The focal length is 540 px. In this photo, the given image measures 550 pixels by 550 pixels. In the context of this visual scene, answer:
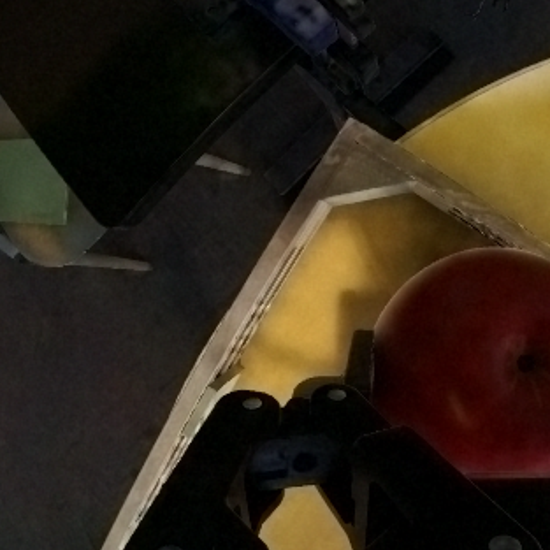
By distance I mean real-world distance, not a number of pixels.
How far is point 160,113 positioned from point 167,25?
0.203 ft

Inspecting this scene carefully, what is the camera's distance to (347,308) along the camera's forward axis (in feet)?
0.914

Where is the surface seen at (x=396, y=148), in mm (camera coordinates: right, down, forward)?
(50, -54, 221)

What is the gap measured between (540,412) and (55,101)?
14.20 inches

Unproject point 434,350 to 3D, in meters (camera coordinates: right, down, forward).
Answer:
(0.038, 0.018, 0.125)

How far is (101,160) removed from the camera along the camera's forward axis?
347 mm

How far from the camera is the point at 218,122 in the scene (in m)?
0.330

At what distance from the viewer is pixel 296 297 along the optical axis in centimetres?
28.4

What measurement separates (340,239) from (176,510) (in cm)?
20.9

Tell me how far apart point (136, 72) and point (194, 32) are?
0.154 feet

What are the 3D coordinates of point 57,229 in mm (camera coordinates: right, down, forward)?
(-442, -90, 1033)

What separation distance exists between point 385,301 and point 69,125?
246 mm

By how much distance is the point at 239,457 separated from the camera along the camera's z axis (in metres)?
0.098

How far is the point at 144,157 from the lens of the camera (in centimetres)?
34.0

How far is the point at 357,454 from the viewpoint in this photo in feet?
0.314

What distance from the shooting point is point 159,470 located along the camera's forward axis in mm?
254

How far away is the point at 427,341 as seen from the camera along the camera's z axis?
0.414ft
